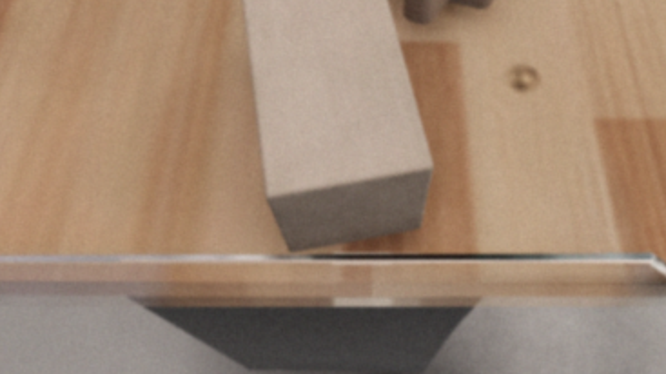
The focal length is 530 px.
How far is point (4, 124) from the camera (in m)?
0.124
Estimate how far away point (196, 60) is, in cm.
13.3
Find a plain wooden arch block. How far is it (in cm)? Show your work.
Pixel: (303, 59)
Edge pixels: (254, 98), (407, 77)
Size in pixels = √((407 − 254)² + (98 − 77)²) = 154 px
Real size ≈ 2.8 cm
Depth = focal length × real size ÷ size in pixels = 530 × 2.8 ÷ 154 = 9.6 cm
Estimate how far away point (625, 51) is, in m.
0.134
